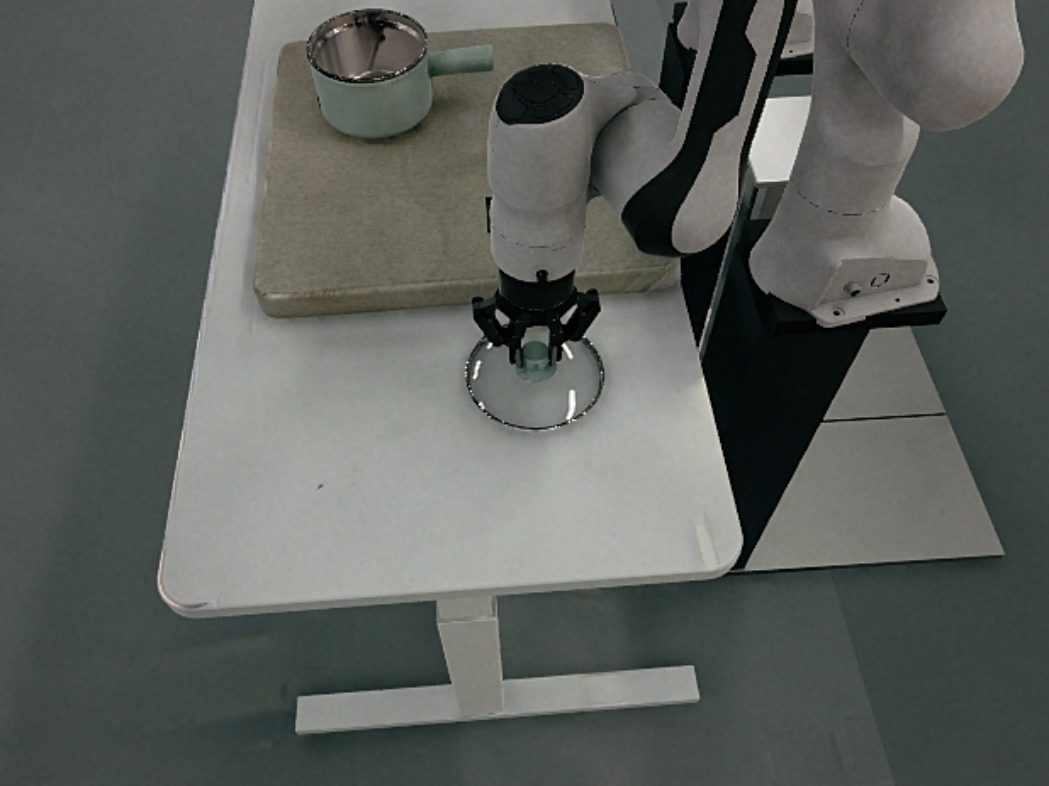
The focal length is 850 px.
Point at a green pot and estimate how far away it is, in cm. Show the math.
Location: (352, 67)
Endpoints: (315, 87), (488, 45)
Span in the image = √((488 - 315)² + (87 - 45)²) = 178 px
Real span ≈ 23.4 cm
Depth = focal length · real span / span in the image = 850 · 23.4 / 178 = 111.7 cm
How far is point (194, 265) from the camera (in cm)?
216.2
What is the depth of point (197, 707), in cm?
154.8
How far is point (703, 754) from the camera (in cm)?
149.1
